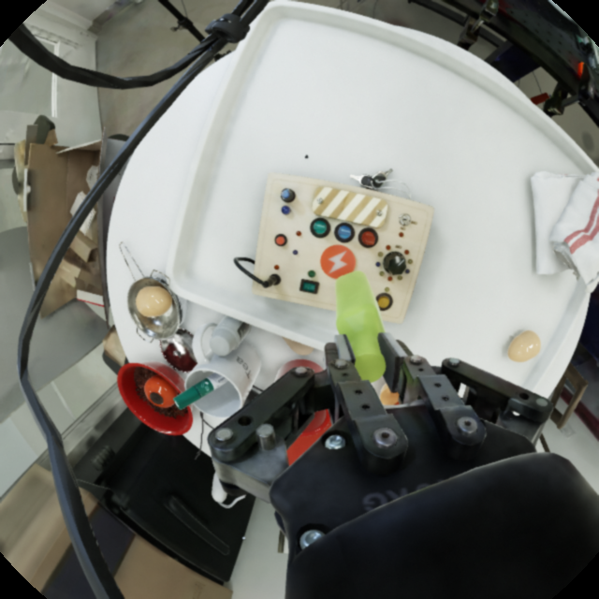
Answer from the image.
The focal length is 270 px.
farther target (the wooden button board at [340, 220], the red round container at [123, 381]) ... red round container
more remote of the egg at [524, 350] and pixel [571, 220] ... egg at [524, 350]
dist the wooden button board at [340, 220] to pixel [571, 220] (centimetres) ... 33.7
the folded white towel at [557, 185] depth value (centimetres) ... 22.7
sensor-to-pixel [422, 216] distance (centimetres) ... 27.6
distance from camera to pixel [311, 428] (centimetres) ... 34.9
range to pixel [162, 85] (centimetres) ... 87.6
depth to pixel [305, 197] (centimetres) ... 28.7
